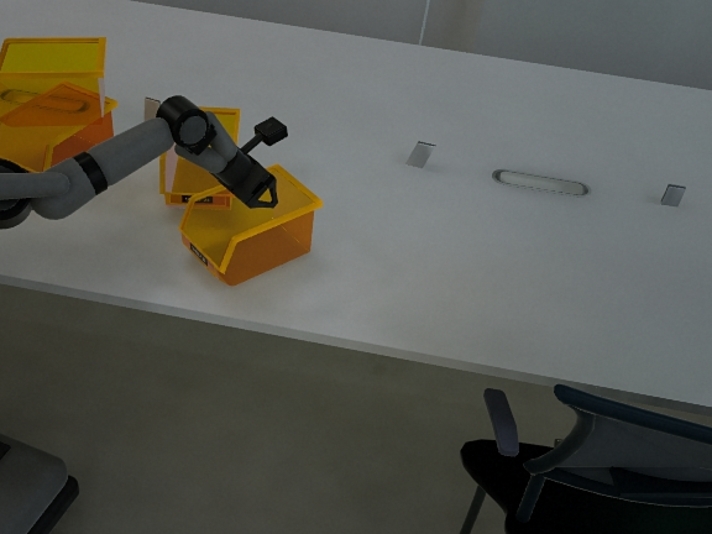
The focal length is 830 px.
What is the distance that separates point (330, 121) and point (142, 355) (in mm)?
914

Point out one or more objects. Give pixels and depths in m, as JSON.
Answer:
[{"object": "yellow-orange bin", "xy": [25, 67], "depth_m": 1.714}, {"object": "cable port", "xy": [546, 184], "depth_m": 1.896}, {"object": "mesh chair", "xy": [650, 469], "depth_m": 1.413}]

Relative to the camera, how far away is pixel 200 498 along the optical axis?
6.781ft

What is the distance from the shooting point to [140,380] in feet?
7.65

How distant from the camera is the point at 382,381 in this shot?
2.41 m

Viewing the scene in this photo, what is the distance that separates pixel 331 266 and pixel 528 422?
1.00m

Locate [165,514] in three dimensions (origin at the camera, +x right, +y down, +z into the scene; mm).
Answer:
(-470, 609, 2024)

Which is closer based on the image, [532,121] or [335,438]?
[532,121]

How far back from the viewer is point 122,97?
2.02 m

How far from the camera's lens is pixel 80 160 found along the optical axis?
45.96 inches

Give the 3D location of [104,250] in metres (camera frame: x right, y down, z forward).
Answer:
(-0.488, -0.032, 1.596)

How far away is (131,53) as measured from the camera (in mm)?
2187

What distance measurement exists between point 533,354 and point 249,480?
0.95 metres

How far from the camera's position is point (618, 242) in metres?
1.76

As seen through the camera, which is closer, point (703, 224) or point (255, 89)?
point (703, 224)

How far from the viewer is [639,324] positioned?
1575 mm

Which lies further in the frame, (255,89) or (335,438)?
(335,438)

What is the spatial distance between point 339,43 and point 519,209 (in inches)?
32.57
